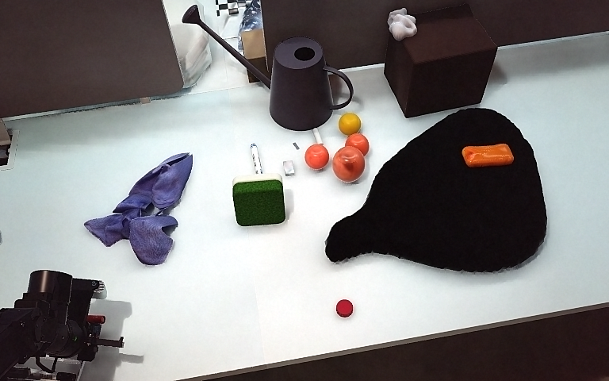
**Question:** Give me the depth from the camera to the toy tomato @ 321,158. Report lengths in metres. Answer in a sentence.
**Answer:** The distance from the camera to the toy tomato @ 321,158 is 1.22 metres.

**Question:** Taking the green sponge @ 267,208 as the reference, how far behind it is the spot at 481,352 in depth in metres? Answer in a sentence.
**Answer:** Depth-wise, the spot at 481,352 exceeds the green sponge @ 267,208 by 0.62 metres.

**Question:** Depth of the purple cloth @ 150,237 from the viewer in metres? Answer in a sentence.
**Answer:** The range from the camera to the purple cloth @ 150,237 is 1.10 metres.

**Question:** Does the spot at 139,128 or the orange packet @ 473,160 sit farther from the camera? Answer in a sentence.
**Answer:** Of the spot at 139,128 and the orange packet @ 473,160, the more remote from the camera is the spot at 139,128.

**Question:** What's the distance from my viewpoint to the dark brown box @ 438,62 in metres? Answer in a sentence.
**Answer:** The scene depth at the dark brown box @ 438,62 is 1.21 metres.

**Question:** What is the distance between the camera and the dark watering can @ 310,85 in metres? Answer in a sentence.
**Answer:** The dark watering can @ 310,85 appears at a camera distance of 1.23 metres.

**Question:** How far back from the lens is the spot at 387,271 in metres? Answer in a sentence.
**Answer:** Relative to the camera, the spot at 387,271 sits at a depth of 1.10 metres.

